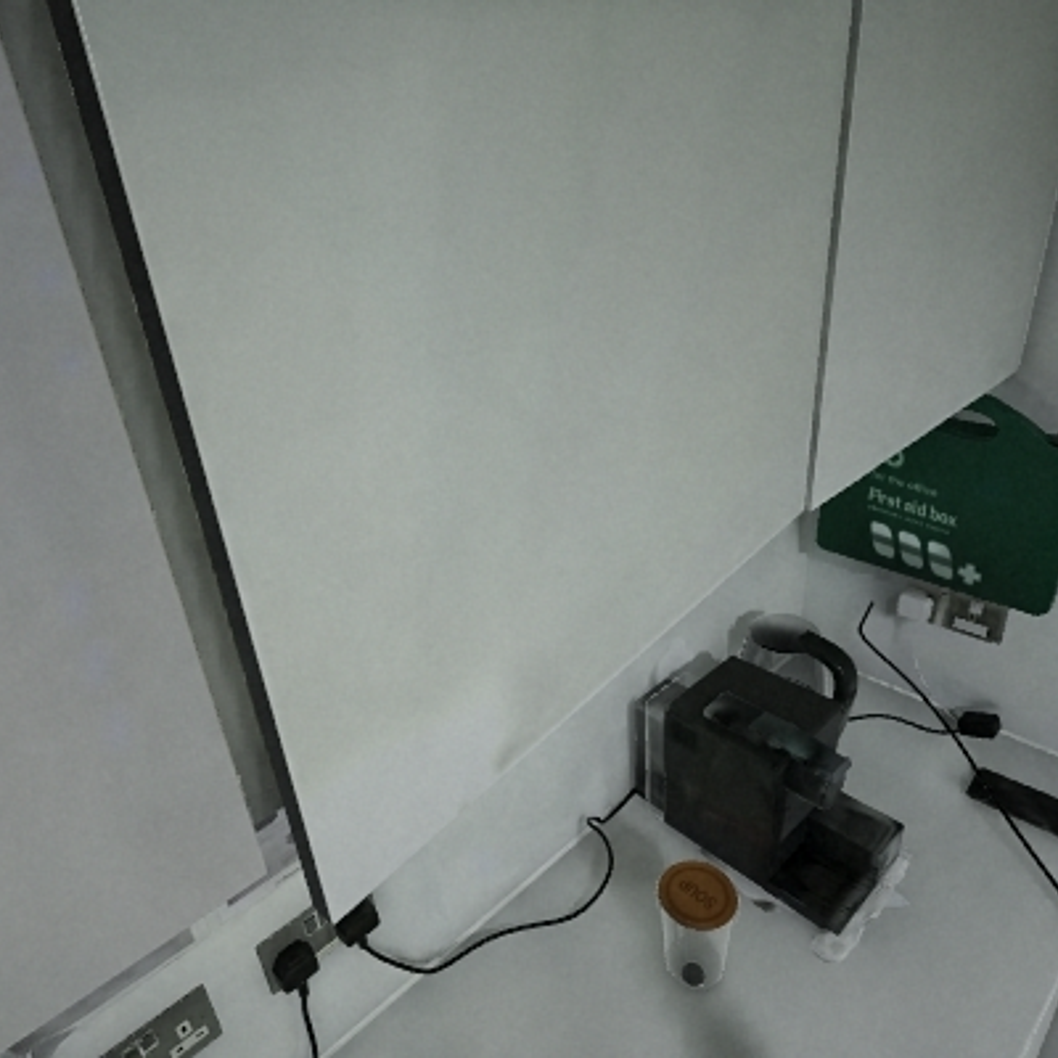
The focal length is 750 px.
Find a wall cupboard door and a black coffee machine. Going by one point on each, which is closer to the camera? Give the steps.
Wall cupboard door: pixel (950, 128), depth ≈ 72.9 cm
Black coffee machine: pixel (739, 805), depth ≈ 106.5 cm
Depths: 72.9 < 106.5
Closer: wall cupboard door
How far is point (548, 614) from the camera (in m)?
0.465
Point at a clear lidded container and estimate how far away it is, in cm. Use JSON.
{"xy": [689, 953], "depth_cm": 94.1}
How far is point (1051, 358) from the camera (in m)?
1.076
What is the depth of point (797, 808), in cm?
107.4
